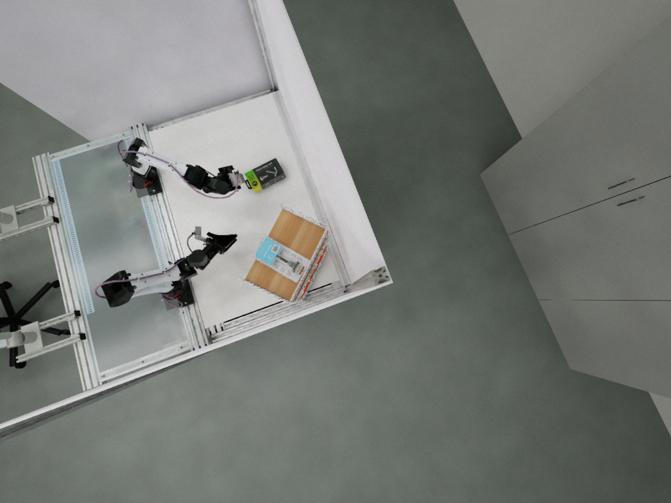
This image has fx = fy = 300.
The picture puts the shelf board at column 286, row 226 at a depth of 3.6 ft.
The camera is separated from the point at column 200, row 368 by 7.0 ft.
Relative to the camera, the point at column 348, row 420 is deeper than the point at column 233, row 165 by 1.7 ft.
